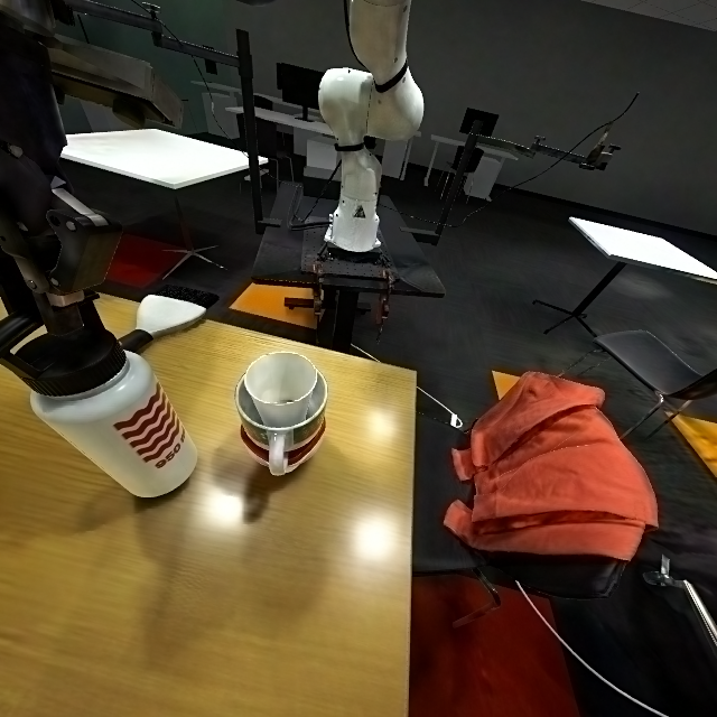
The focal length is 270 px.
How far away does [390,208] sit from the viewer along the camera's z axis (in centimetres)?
132.5

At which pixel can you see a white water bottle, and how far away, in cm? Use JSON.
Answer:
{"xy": [158, 457], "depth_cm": 32.2}

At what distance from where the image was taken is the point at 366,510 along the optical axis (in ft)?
1.39

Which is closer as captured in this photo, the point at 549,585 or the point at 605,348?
the point at 549,585

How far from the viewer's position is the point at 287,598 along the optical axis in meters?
0.34

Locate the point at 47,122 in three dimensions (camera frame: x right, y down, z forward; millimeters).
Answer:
(-180, -136, 154)

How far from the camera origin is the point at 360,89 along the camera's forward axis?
23.63 inches

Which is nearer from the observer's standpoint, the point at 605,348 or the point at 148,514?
the point at 148,514

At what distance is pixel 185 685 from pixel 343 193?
95.1 centimetres

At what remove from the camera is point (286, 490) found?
1.394 ft

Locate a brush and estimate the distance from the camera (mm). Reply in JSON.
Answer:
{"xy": [174, 305], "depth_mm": 644}

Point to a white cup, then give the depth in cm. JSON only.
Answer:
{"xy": [285, 397], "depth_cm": 42.3}

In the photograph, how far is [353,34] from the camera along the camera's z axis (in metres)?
0.51

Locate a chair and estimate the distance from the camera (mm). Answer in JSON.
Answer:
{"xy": [658, 383], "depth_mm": 1268}

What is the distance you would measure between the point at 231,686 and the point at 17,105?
502 mm

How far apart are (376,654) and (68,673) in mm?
320

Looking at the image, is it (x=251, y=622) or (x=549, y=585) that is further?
(x=549, y=585)

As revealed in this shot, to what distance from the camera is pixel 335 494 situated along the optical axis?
43.2 cm

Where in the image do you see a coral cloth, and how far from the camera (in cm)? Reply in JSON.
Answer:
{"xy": [571, 454], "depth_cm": 51.3}

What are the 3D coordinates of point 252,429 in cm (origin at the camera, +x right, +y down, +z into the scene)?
(-13.0, 8.8, 32.9)

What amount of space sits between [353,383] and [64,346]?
1.472ft

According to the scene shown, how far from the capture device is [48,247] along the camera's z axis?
0.603ft
